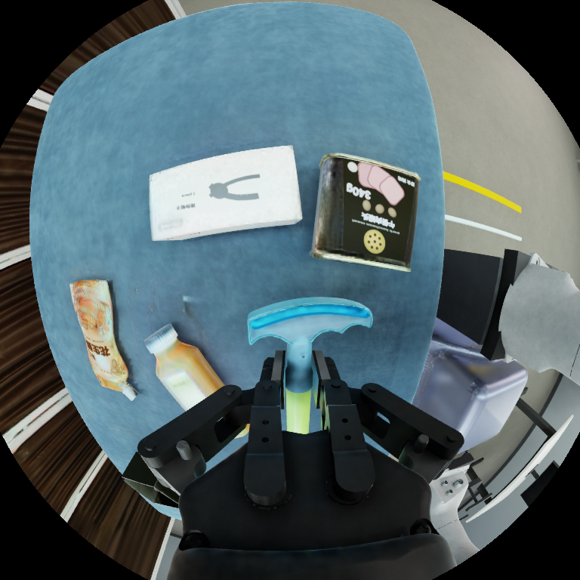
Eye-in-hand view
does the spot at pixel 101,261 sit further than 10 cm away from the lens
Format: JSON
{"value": true}
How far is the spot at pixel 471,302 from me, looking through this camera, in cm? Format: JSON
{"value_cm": 28.6}
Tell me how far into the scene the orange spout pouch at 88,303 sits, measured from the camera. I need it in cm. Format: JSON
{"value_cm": 21.5}
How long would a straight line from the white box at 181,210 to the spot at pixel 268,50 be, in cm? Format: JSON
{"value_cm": 24.2}
